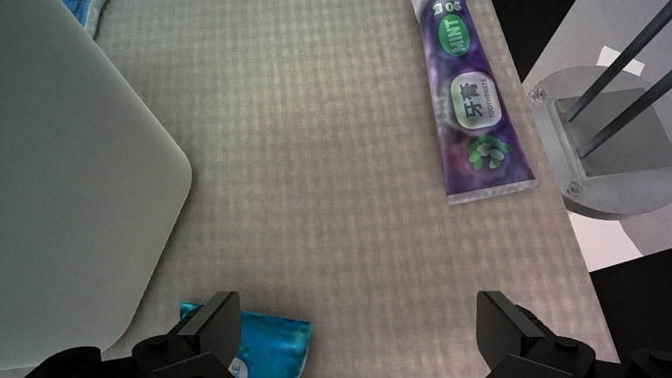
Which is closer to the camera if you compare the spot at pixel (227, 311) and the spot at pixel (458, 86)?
spot at pixel (227, 311)
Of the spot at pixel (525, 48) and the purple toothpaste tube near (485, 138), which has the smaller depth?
purple toothpaste tube near (485, 138)
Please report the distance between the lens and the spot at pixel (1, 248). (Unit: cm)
12.8
